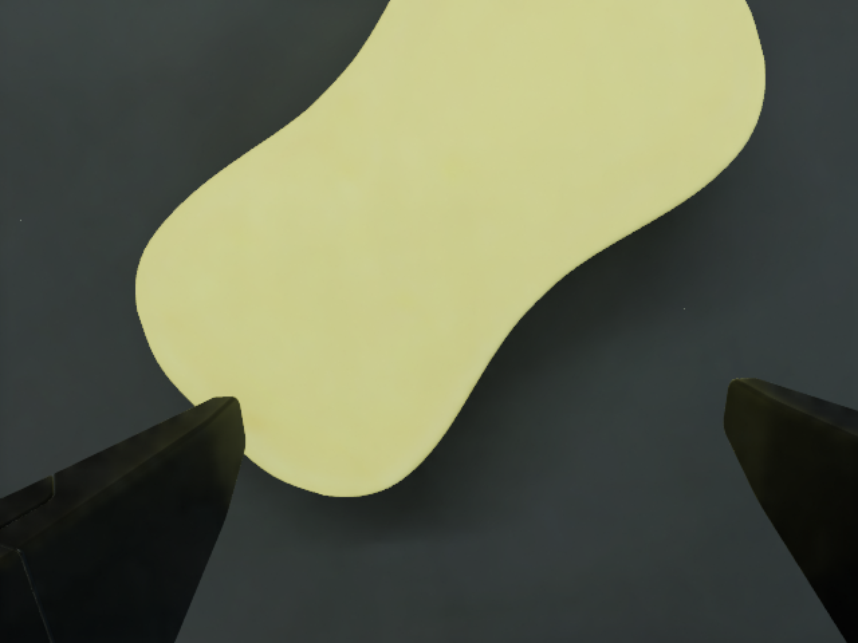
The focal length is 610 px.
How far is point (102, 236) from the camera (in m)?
0.277
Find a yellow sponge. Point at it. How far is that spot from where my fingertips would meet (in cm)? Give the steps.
Where the fingertips would meet: at (482, 416), depth ≈ 11.0 cm
Yellow sponge: at (330, 302), depth ≈ 20.8 cm
Forward = object depth - fingertip depth = 20.8 - 11.0 = 9.8 cm
Right of the fingertips ≈ -4.3 cm
Down from the fingertips ≈ -2.4 cm
Total distance = √(forward² + right² + down²) = √(9.8² + (-4.3)² + (-2.4)²) = 11.0 cm
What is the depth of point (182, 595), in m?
0.088
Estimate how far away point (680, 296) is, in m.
0.264
